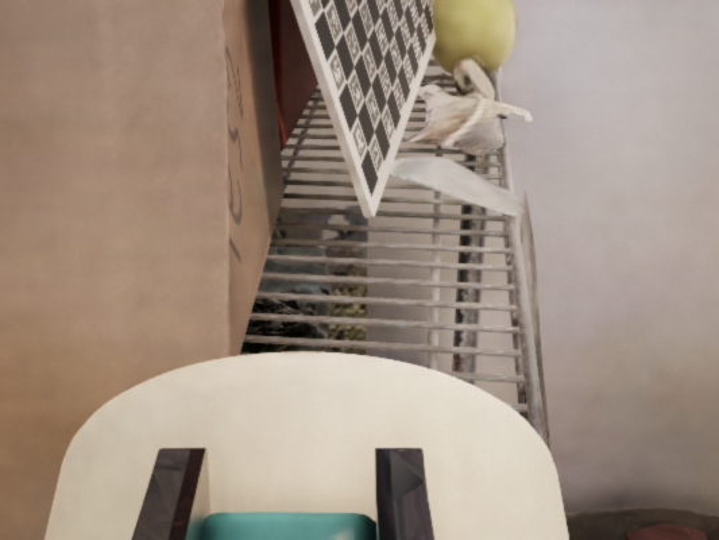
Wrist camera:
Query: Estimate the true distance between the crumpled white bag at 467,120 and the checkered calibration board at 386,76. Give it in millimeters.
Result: 91 mm
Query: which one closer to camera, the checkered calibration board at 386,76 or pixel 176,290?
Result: pixel 176,290
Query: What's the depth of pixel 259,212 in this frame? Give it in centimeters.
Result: 48.5 cm
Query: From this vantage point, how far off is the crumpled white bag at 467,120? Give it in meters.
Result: 0.629 m
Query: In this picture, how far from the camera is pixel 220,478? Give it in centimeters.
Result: 16.3 cm
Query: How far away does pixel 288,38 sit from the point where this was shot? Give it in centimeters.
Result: 61.7 cm
